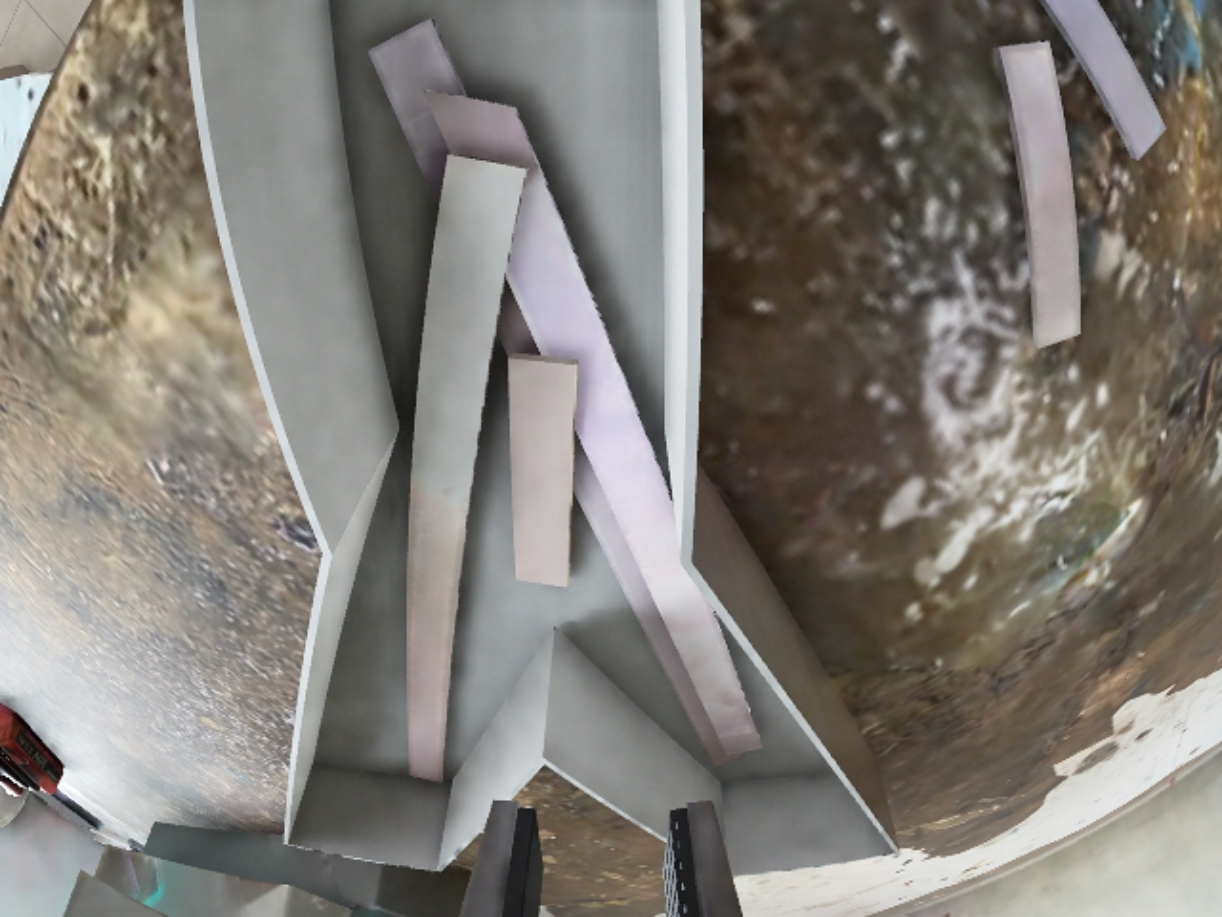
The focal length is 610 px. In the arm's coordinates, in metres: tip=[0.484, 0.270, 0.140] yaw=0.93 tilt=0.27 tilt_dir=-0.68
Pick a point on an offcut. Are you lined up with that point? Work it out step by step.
Offcut: pixel (531, 388)
Where the gripper would land: (608, 534)
Offset right in the image: about -0.017 m
Offset up in the image: about 0.047 m
Image right, in the arm's axes = (cos(yaw), sin(yaw)) = (cos(0.93), sin(0.93)) = (0.598, 0.802)
Image up, in the arm's axes = (-sin(yaw), cos(yaw)) = (-0.802, 0.598)
Move = offset right * image right + offset up * image up = -0.017 * (0.598, 0.802) + 0.047 * (-0.802, 0.598) = (-0.048, 0.014) m
New position = tip + move = (0.484, 0.270) + (-0.048, 0.014) = (0.436, 0.284) m
Distance to move = sqrt((-0.048)^2 + 0.014^2) = 0.050 m
Lined up (within 0.02 m)? 0.050 >= 0.02, so no
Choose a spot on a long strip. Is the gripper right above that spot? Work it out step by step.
Long strip: pixel (449, 386)
Where the gripper would land: (608, 534)
Offset right in the image: about -0.036 m
Offset up in the image: about 0.048 m
Image right, in the arm's axes = (cos(yaw), sin(yaw)) = (cos(0.93), sin(0.93)) = (0.598, 0.802)
Image up, in the arm's axes = (-sin(yaw), cos(yaw)) = (-0.802, 0.598)
Move = offset right * image right + offset up * image up = -0.036 * (0.598, 0.802) + 0.048 * (-0.802, 0.598) = (-0.060, 0.000) m
New position = tip + move = (0.484, 0.270) + (-0.060, 0.000) = (0.424, 0.270) m
Distance to move = sqrt((-0.060)^2 + 0.000^2) = 0.060 m
Lined up (within 0.02 m)? 0.060 >= 0.02, so no
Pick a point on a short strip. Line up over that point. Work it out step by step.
Short strip: pixel (1037, 155)
Where the gripper would land: (608, 534)
Offset right in the image: about 0.102 m
Offset up in the image: about 0.110 m
Image right, in the arm's axes = (cos(yaw), sin(yaw)) = (cos(0.93), sin(0.93)) = (0.598, 0.802)
Image up, in the arm's axes = (-sin(yaw), cos(yaw)) = (-0.802, 0.598)
Move = offset right * image right + offset up * image up = 0.102 * (0.598, 0.802) + 0.110 * (-0.802, 0.598) = (-0.027, 0.148) m
New position = tip + move = (0.484, 0.270) + (-0.027, 0.148) = (0.457, 0.418) m
Distance to move = sqrt((-0.027)^2 + 0.148^2) = 0.150 m
Already lined up (within 0.02 m)? 0.150 >= 0.02, so no
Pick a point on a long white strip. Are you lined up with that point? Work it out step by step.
Long white strip: pixel (413, 54)
Where the gripper would land: (608, 534)
Offset right in the image: about -0.038 m
Offset up in the image: about 0.121 m
Image right, in the arm's axes = (cos(yaw), sin(yaw)) = (cos(0.93), sin(0.93)) = (0.598, 0.802)
Image up, in the arm's axes = (-sin(yaw), cos(yaw)) = (-0.802, 0.598)
Move = offset right * image right + offset up * image up = -0.038 * (0.598, 0.802) + 0.121 * (-0.802, 0.598) = (-0.120, 0.042) m
New position = tip + move = (0.484, 0.270) + (-0.120, 0.042) = (0.364, 0.312) m
Distance to move = sqrt((-0.120)^2 + 0.042^2) = 0.127 m
Lined up (within 0.02 m)? 0.127 >= 0.02, so no
